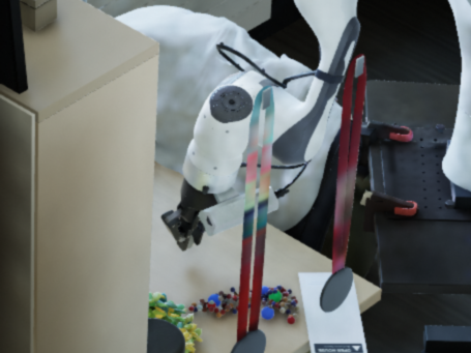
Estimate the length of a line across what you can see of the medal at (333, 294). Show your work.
Actual span ≈ 7.7 cm
Edge pixels: (325, 311), (347, 267)
Span in pixels = √((347 - 325)² + (311 - 267)²) = 49 px
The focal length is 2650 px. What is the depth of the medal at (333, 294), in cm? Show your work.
Distance = focal length × actual span / span in pixels = 2650 × 7.7 / 49 = 416.4 cm
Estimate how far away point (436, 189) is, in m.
4.679
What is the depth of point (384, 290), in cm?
447.5
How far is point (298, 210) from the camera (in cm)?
455.1
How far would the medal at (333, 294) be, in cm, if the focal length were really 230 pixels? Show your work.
Distance = focal length × actual span / span in pixels = 230 × 7.7 / 49 = 36.1 cm
